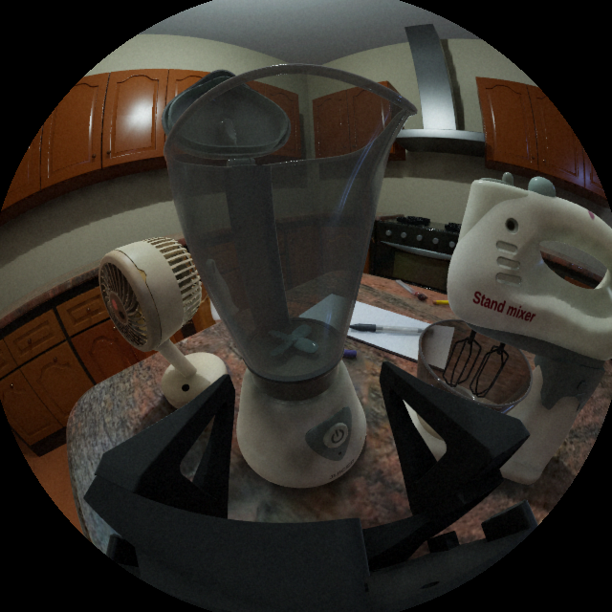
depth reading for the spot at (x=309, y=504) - 11.0 centimetres
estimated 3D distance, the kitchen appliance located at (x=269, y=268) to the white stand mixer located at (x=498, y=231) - 11.2 centimetres
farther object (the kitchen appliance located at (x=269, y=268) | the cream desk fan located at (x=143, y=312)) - The cream desk fan
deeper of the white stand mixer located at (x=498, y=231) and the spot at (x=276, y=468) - The spot at (x=276, y=468)
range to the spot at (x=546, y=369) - 7.9 centimetres
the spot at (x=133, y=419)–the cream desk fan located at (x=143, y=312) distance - 15.0 centimetres
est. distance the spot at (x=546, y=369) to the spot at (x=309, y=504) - 18.8 centimetres
